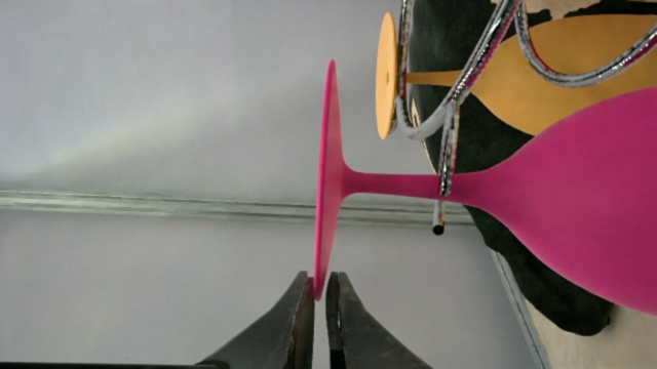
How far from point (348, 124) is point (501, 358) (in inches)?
16.58

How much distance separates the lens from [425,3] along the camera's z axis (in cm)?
43.2

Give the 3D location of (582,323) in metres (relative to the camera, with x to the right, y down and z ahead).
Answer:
(0.236, 0.129, 0.429)

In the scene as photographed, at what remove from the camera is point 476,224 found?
17.76 inches

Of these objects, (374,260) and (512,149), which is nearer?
(512,149)

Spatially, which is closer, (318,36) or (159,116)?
(318,36)

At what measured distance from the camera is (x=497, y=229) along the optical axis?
43.4cm

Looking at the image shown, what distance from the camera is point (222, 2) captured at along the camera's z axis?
0.66 metres

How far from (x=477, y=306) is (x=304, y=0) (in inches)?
20.76

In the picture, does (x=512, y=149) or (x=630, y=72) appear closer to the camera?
(x=630, y=72)

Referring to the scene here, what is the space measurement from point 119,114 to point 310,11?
360mm

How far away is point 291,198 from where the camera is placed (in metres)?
0.87

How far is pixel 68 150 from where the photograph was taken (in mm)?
807

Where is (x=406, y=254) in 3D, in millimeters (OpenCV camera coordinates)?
(134, 122, 801)

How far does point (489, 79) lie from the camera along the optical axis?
0.942ft

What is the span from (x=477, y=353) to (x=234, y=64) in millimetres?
555

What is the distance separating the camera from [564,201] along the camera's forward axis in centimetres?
13.5
